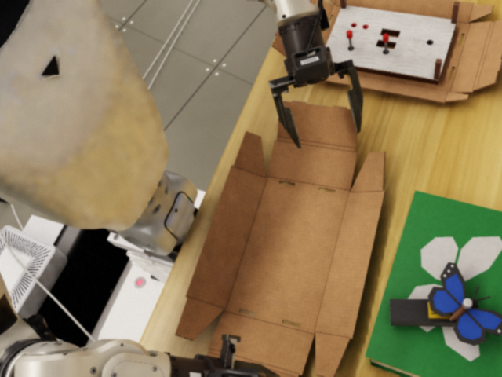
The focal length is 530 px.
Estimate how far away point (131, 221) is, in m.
0.660
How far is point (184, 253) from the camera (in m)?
0.785
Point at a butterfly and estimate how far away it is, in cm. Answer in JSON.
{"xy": [488, 321], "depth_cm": 56.4}
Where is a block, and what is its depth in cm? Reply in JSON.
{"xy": [414, 312], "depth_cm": 60.1}
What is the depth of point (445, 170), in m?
0.760
